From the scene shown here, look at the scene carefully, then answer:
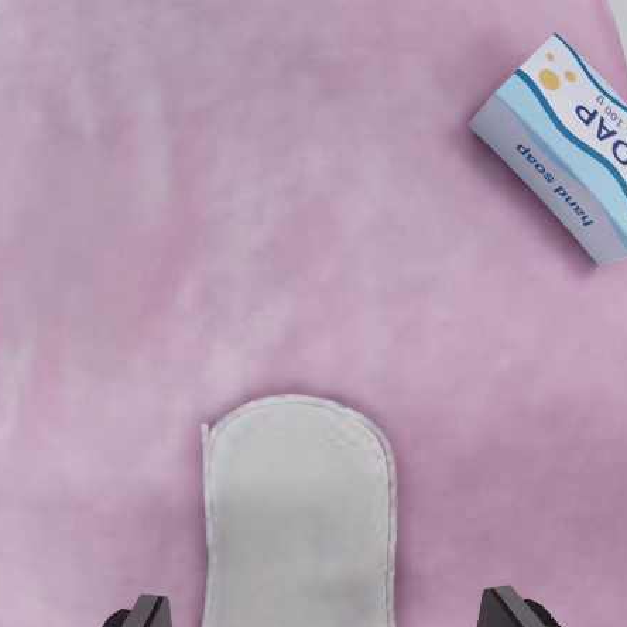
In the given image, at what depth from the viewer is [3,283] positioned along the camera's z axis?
20.1 centimetres

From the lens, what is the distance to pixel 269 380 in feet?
0.673

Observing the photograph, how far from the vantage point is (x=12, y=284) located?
7.92 inches

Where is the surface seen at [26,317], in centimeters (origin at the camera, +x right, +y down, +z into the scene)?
(-13.5, 0.3, 20.1)

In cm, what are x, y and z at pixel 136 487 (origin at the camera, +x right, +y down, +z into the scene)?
(-7.9, 7.9, 20.0)

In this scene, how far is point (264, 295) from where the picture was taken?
0.207 metres

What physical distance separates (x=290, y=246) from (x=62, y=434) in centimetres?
13.6

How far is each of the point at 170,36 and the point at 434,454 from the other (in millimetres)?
238

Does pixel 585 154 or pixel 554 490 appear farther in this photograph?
pixel 554 490

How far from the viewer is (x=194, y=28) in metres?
0.211

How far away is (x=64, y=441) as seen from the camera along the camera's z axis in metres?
0.199

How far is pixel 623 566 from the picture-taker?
0.209 metres

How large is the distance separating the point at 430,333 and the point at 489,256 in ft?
0.150

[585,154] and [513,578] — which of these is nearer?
[585,154]

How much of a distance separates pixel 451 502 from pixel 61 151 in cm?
24.8

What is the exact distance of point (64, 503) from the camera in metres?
0.198
